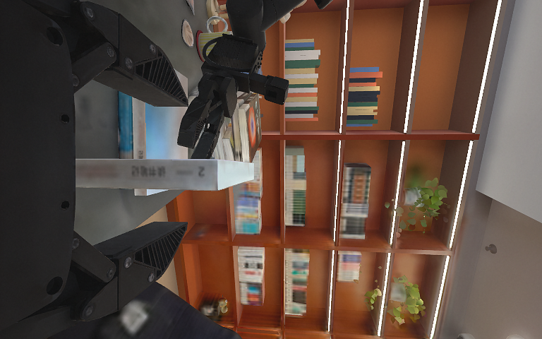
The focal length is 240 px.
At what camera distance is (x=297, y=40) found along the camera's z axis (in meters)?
1.64

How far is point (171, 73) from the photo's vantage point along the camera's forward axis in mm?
152

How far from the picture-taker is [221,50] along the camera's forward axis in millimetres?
491

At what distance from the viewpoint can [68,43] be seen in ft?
0.31

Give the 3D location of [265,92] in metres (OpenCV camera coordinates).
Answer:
(-0.012, -0.151, 0.477)

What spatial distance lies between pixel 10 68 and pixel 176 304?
871 mm

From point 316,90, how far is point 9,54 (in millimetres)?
1774

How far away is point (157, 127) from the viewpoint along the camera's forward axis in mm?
414

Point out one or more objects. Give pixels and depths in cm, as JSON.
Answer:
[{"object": "small cream shell", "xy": [185, 34], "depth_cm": 62.6}]

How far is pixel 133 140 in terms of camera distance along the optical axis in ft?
1.29

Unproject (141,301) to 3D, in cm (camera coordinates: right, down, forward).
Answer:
(-37.2, 37.8, 69.5)

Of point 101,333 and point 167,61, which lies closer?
point 167,61

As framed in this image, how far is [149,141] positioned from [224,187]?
25.7 cm

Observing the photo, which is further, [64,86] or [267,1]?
[267,1]

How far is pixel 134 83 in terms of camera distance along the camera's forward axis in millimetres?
129

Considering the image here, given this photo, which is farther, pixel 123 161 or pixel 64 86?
pixel 123 161

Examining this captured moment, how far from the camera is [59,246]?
6.7cm
